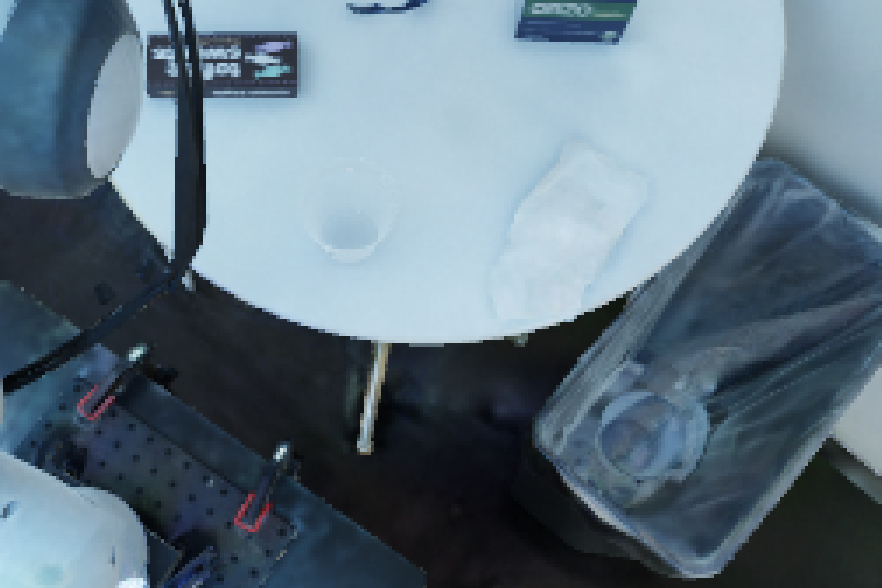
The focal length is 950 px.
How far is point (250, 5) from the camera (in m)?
1.009
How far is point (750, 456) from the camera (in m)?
1.313
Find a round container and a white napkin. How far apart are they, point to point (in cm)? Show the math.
Round container: at (638, 442), depth ~ 172.4 cm
White napkin: at (579, 197), depth ~ 91.9 cm
Gap across the image ~ 42.9 cm
Depth gap = 172.4 - 91.9 = 80.5 cm
Distance = sqrt(gap across the image**2 + depth gap**2) = sqrt(42.9**2 + 80.5**2) = 91.2 cm
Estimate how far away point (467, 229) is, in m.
0.937
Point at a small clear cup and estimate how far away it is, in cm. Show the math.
Location: (355, 208)
Edges: (312, 168), (384, 240)
Apparent size = sqrt((384 - 312)**2 + (240 - 168)**2) = 102 px
Actual size ~ 10.2 cm
Depth = focal length * actual size / apparent size = 950 * 10.2 / 102 = 95.0 cm
